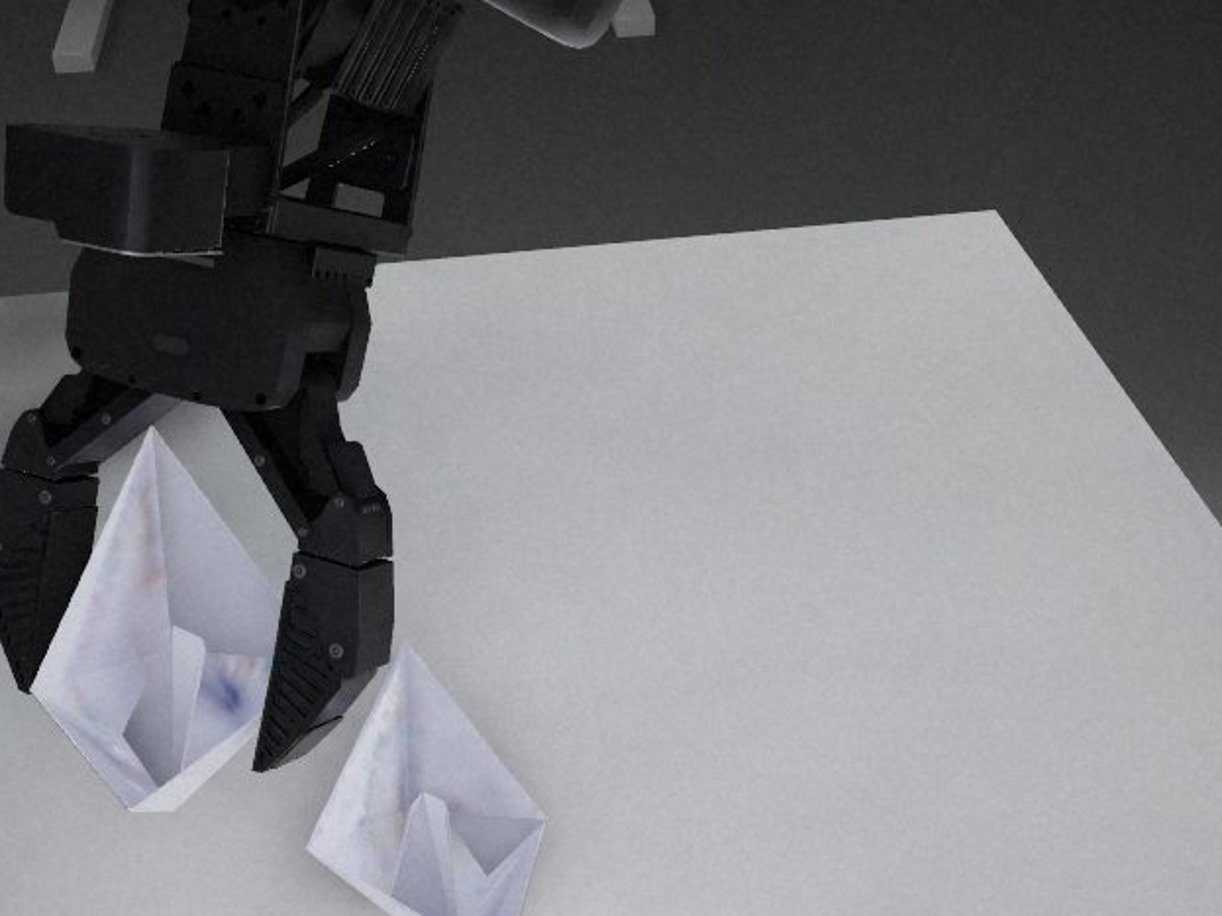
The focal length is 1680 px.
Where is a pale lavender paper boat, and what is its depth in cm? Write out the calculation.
Position in the image: (405, 777)
Edge pixels: (347, 763), (537, 853)
Apparent size = √((537 − 347)² + (853 − 763)²) = 210 px
Actual size ≈ 7.9 cm
Depth = focal length × actual size / apparent size = 1680 × 7.9 / 210 = 63.2 cm
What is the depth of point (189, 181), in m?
0.443
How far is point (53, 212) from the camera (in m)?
0.435
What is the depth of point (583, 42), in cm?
53.3
